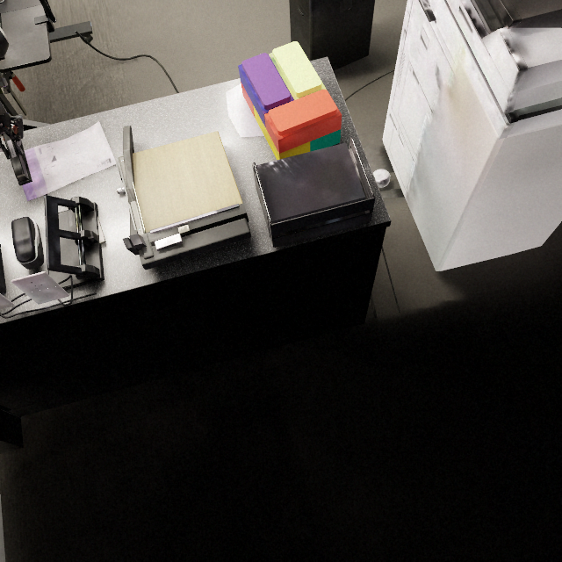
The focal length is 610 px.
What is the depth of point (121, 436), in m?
2.339
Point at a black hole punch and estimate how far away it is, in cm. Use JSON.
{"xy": [78, 242], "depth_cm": 162.5}
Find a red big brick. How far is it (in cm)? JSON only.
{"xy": [321, 111], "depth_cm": 164.8}
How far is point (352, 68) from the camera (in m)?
2.986
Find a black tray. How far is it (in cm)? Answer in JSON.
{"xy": [284, 234], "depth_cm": 167.1}
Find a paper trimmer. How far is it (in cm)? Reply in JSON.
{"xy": [173, 217], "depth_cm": 165.5}
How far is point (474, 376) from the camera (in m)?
2.360
